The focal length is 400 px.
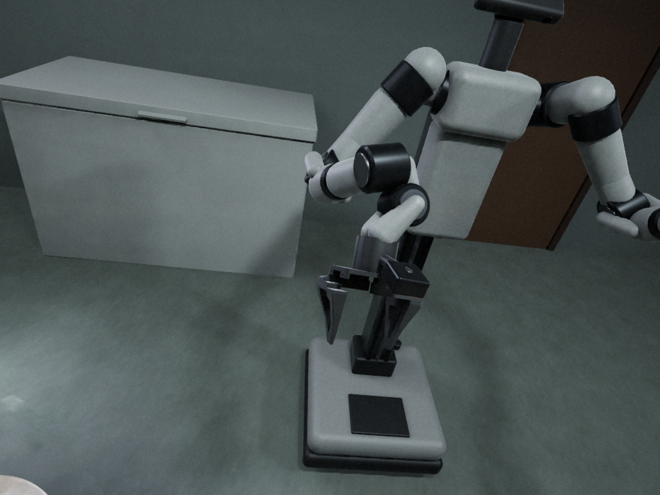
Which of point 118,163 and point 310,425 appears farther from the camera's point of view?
point 118,163

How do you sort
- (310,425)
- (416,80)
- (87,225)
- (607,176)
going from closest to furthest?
(416,80) < (607,176) < (310,425) < (87,225)

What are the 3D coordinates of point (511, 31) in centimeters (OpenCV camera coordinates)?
(36.1, -42.8, 78.6)

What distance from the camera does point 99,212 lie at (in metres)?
1.92

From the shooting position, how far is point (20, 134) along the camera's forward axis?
1693 mm

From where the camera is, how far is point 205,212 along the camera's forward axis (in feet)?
6.44

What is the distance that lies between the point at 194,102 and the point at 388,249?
1.59 metres

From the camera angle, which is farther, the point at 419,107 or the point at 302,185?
the point at 302,185

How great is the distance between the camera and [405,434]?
1319 millimetres

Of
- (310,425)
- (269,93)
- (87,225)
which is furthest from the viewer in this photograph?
(269,93)

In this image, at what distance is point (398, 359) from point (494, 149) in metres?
0.98

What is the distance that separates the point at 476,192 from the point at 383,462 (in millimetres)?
949

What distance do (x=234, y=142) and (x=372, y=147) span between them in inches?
55.20

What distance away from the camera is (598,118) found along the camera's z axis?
0.77 m

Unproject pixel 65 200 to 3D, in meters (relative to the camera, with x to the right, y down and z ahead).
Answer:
(-1.254, -0.222, 1.876)

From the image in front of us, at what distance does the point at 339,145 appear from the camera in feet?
2.55

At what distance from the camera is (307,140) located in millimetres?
1783

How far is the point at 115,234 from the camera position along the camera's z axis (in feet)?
6.55

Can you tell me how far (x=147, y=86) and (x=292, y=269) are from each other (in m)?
1.15

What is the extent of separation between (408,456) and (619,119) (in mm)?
1127

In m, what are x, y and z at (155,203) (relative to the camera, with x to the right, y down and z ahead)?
(-0.848, -0.211, 1.919)

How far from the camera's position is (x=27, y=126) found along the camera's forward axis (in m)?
1.68

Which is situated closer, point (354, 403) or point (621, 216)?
point (621, 216)
